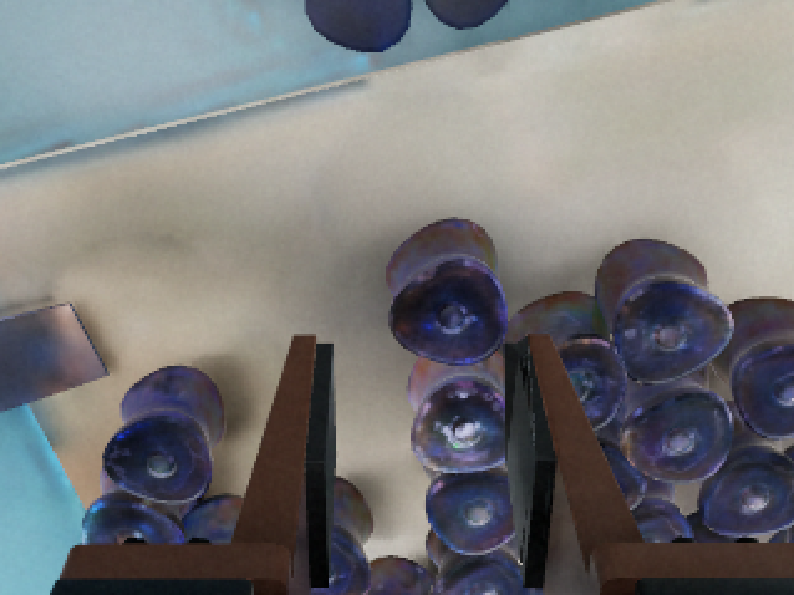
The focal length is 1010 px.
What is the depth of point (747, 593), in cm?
11.6
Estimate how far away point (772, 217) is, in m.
0.205
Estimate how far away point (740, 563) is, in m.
0.120
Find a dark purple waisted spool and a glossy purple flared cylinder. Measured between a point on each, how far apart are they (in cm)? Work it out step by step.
Dark purple waisted spool: at (180, 424), depth ≈ 20.6 cm
Glossy purple flared cylinder: at (436, 290), depth ≈ 19.0 cm
Gap across the image ≈ 5.8 cm
Depth gap = 20.6 - 19.0 = 1.6 cm
Total distance = √(gap across the image² + depth gap²) = √(5.8² + 1.6²) = 6.0 cm
